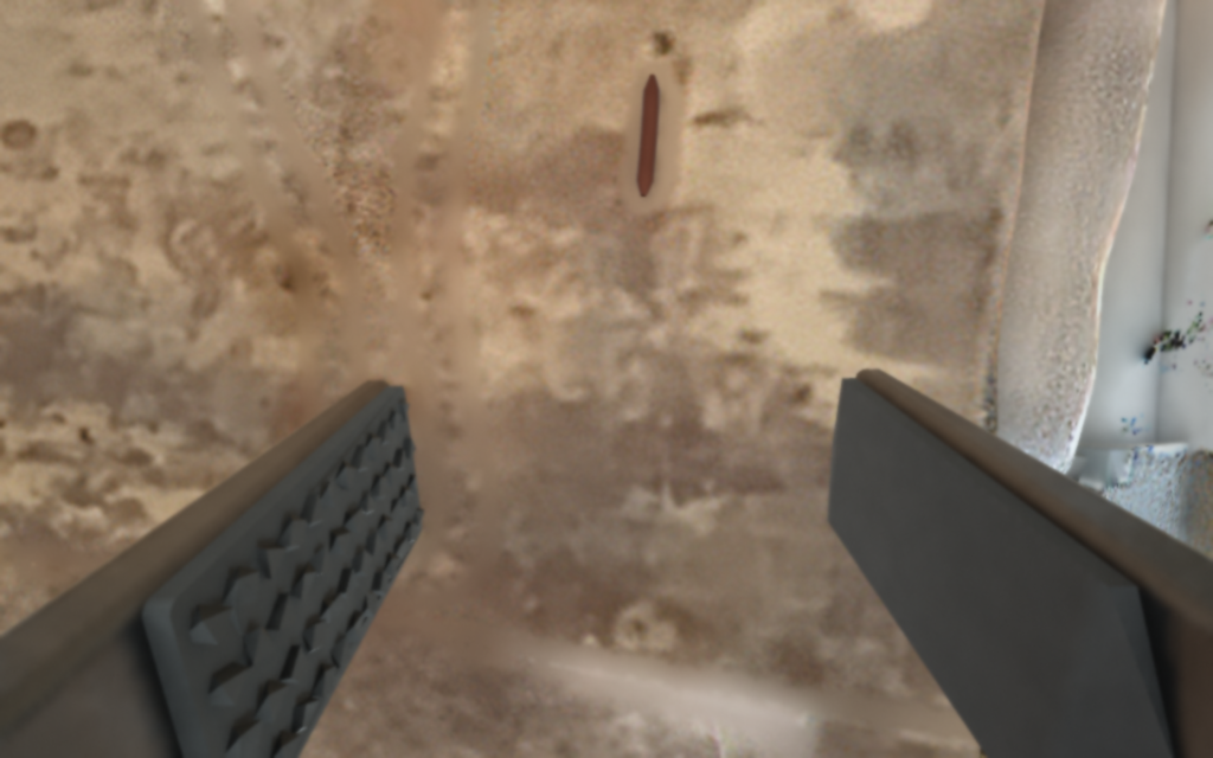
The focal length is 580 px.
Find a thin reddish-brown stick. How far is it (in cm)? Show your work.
Position in the image: (654, 111)
Edges: (644, 196), (653, 74)
Span in pixels = √((653 − 644)² + (196 − 74)²) = 122 px
Actual span ≈ 3.3 cm
Distance = focal length × actual span / span in pixels = 580 × 3.3 / 122 = 15.7 cm
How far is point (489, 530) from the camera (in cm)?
16.2
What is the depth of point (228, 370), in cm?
17.2
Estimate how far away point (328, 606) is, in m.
0.061
